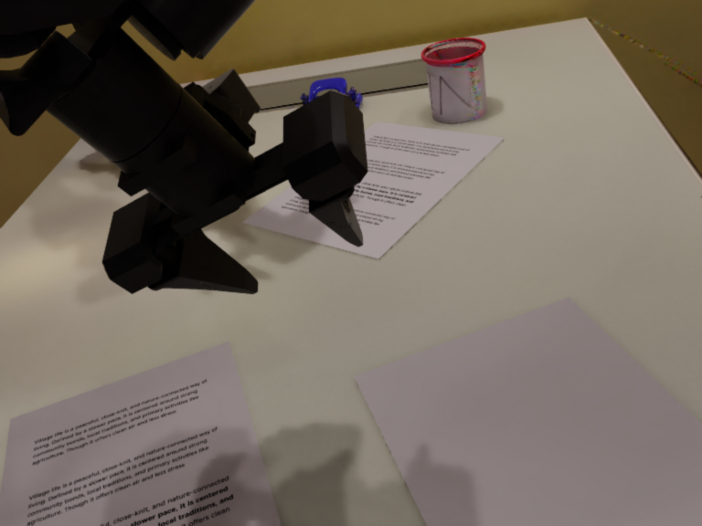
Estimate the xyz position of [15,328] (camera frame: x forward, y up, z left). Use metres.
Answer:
(0.762, -0.072, 0.370)

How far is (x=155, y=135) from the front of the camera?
0.358 meters

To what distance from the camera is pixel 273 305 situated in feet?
2.322

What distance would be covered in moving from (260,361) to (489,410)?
0.219 meters

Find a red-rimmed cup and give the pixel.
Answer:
[447,84]

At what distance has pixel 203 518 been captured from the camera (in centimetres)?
50.7

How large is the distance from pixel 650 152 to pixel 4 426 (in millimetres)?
751

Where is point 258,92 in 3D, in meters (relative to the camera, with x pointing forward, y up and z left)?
(1.239, 0.306, 0.167)

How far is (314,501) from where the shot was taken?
502 millimetres

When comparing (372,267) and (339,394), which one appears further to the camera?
(372,267)

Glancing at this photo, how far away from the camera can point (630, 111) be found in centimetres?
91.3

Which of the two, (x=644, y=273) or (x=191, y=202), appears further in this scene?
(x=644, y=273)

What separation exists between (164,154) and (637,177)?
1.940ft

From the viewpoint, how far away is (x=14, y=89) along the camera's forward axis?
1.075ft

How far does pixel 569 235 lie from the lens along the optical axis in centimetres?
71.2

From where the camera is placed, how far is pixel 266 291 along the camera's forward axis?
730 mm

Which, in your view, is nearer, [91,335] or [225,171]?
[225,171]

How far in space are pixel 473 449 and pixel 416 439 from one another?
0.044m
